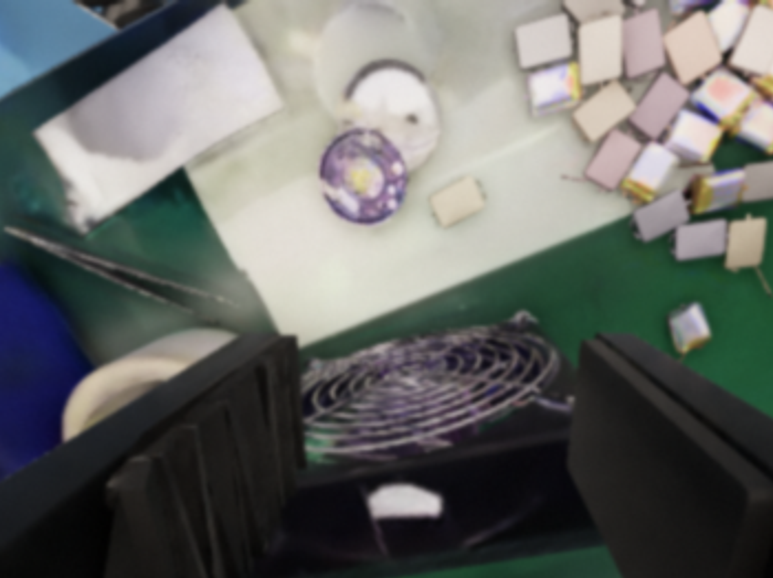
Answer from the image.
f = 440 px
Prompt: is the round purple disc at (365, 168) over 0.02 metres wide
Response: Yes

Prompt: Estimate how far from the lens the white paper sheet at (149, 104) is.
Response: 0.21 metres

Prompt: Where along the depth axis is the grey battery at (758, 184), counting from the camera?
Response: 0.21 metres

